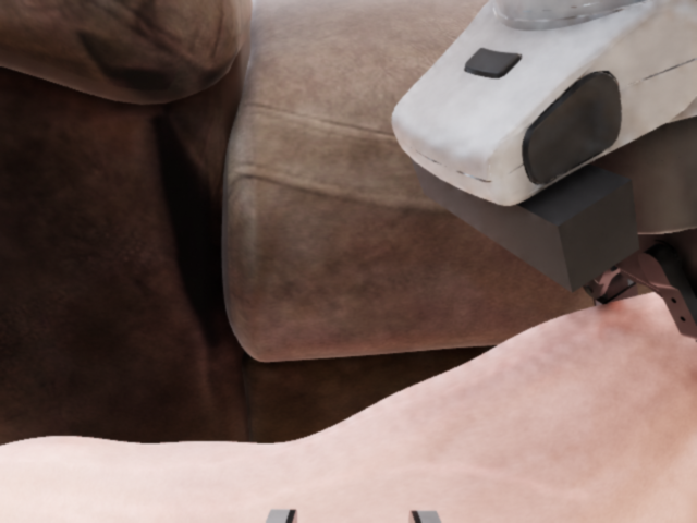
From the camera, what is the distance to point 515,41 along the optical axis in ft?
0.538

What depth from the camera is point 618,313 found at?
27.1cm

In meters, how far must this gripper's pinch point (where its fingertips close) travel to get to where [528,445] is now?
0.140

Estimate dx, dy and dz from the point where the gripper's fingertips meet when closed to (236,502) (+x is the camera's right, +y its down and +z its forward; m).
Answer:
(-0.052, 0.034, 0.108)

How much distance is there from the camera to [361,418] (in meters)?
0.273

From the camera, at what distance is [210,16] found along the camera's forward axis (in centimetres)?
26.7

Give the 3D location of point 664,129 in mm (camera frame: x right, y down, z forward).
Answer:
(97, -41, 165)

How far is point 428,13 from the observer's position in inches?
15.27

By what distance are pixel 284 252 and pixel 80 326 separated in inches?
6.25

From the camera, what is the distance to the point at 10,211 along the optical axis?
1.043 ft

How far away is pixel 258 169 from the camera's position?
308 mm

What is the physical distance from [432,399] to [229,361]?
7.99 inches

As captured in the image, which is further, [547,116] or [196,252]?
[196,252]

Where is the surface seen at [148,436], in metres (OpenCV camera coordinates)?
(-0.161, 0.141, 0.434)

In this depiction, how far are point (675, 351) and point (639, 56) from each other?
165 millimetres

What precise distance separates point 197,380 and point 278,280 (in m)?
0.132

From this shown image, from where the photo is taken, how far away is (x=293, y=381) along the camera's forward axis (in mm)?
438

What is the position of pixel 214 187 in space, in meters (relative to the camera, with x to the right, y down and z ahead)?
(-0.083, -0.045, 0.331)

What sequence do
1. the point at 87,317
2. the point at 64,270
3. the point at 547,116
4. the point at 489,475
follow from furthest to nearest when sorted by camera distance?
1. the point at 87,317
2. the point at 64,270
3. the point at 489,475
4. the point at 547,116

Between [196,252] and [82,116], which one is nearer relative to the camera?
[82,116]

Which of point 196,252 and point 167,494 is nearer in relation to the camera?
point 167,494

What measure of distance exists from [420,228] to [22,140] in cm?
23.6

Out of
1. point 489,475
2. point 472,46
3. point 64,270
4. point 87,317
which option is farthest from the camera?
point 87,317

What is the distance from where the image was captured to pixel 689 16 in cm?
13.6

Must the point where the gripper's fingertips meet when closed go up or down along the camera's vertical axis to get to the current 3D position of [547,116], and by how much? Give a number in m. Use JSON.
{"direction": "up", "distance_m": 0.114}

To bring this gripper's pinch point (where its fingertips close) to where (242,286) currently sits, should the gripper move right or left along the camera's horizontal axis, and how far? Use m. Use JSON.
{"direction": "left", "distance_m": 0.070}

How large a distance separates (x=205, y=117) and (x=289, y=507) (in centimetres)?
20.9
